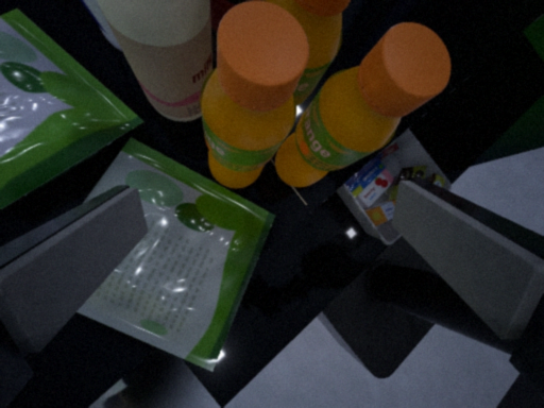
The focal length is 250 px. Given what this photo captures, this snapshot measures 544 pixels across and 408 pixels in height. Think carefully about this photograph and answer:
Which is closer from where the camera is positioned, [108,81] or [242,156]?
[242,156]

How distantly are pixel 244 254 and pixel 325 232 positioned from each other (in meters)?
0.512

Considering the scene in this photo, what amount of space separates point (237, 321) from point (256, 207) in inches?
19.11

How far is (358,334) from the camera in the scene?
1.004 m

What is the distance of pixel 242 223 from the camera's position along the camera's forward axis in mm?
206

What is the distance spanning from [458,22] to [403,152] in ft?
1.427

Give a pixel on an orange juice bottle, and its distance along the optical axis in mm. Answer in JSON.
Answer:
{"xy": [354, 136], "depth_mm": 127}

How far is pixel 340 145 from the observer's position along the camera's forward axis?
13.3 cm

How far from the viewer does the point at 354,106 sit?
11.8 centimetres

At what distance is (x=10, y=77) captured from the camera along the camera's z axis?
0.530 ft

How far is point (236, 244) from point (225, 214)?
0.027 meters

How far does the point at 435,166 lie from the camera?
680mm

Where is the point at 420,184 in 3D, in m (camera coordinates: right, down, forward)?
(0.047, -0.006, 0.079)

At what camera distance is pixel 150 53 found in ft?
0.461

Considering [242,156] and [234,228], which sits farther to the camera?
[234,228]

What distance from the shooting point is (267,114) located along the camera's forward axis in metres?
0.106

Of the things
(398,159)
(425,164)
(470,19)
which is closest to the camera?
(470,19)

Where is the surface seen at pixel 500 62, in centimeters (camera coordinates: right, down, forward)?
(82.2, -50.9, 89.6)
